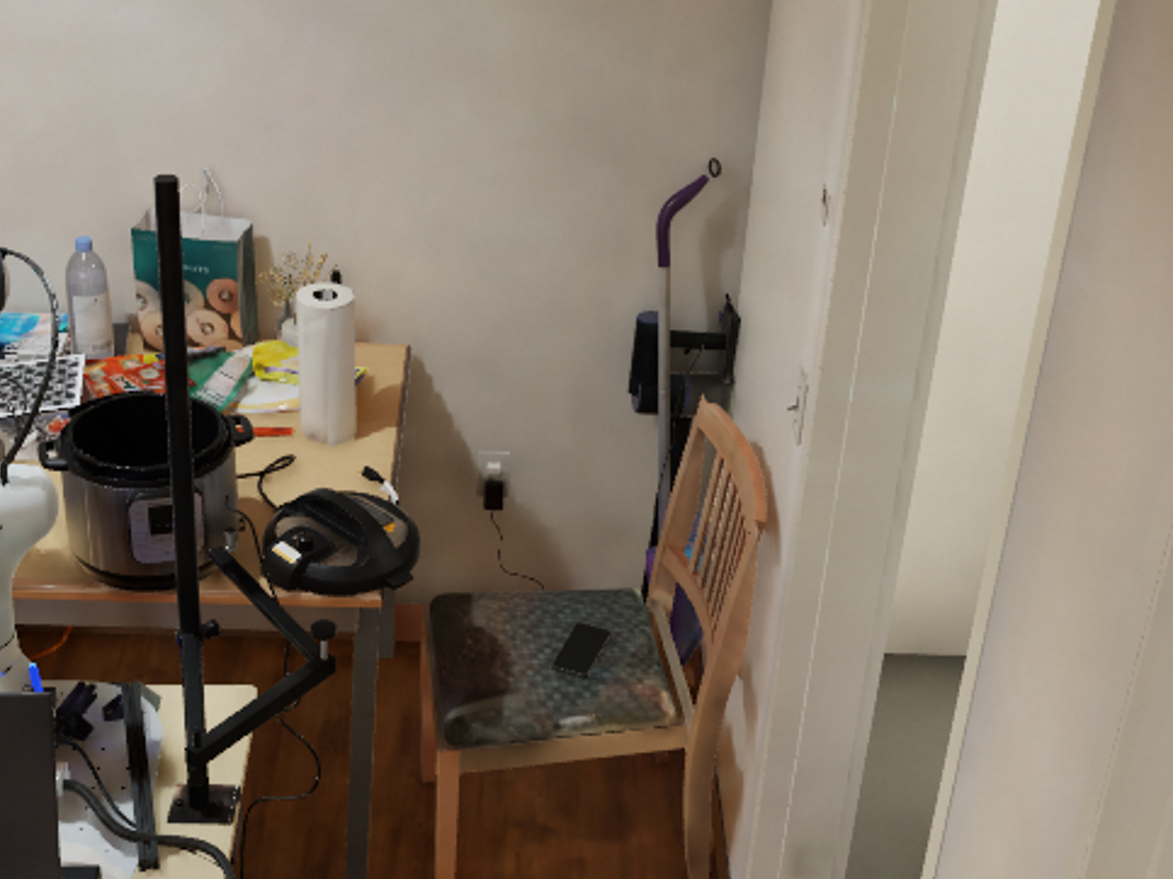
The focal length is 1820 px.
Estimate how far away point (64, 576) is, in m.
2.958
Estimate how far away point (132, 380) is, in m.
3.410
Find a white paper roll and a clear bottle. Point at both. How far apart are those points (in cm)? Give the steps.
White paper roll: at (329, 307), depth ≈ 324.2 cm
Clear bottle: at (91, 326), depth ≈ 347.9 cm
Gap across the image ≈ 49.9 cm
Depth gap = 347.9 − 324.2 = 23.7 cm
Straight-line distance = √(gap across the image² + depth gap²) = √(49.9² + 23.7²) = 55.2 cm
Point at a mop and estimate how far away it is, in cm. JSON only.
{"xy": [676, 202], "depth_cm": 356.0}
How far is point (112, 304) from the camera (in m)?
3.681
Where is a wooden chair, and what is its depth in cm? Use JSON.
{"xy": [537, 712], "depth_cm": 323.0}
